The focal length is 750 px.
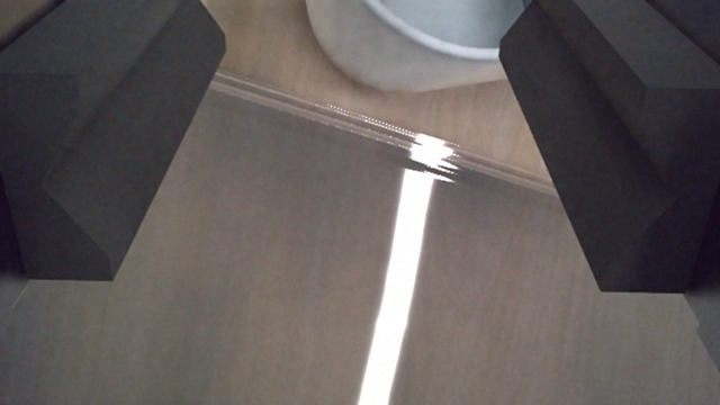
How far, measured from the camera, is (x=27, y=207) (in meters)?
0.06

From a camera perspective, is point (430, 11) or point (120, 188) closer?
point (120, 188)

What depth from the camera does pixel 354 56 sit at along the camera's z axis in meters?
0.21

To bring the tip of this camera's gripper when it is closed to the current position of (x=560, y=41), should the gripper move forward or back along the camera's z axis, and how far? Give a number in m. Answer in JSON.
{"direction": "back", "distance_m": 0.018}

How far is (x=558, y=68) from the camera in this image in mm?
94

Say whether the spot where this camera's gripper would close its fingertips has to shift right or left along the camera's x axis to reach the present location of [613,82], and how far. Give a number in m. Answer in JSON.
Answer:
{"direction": "right", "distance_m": 0.021}

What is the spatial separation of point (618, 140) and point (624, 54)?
0.01 m

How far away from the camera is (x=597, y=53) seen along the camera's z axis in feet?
0.23

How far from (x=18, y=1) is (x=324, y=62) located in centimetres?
17.5

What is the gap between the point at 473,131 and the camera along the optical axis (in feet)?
0.82

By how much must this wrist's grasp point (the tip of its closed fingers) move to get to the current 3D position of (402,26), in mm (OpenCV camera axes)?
(8, -5, 47)

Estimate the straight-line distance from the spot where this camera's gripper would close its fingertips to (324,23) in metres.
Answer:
0.09

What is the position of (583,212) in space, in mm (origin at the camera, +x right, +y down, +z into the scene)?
(21, 1, 72)

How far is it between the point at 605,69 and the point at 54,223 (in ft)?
0.16

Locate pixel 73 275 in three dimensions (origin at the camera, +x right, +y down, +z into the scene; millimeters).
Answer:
(-25, 6, 66)

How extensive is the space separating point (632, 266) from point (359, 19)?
4.81 inches

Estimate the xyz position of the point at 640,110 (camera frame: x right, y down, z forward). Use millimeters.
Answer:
(22, -7, 58)

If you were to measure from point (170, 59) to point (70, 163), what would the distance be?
3.2cm

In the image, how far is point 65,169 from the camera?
0.07 m

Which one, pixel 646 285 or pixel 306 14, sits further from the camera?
pixel 306 14

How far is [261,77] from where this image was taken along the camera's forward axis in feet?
0.78

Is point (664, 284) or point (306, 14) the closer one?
point (664, 284)

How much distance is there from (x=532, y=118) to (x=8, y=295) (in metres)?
0.06

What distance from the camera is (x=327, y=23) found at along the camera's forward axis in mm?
204

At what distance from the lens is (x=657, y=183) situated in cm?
6.5
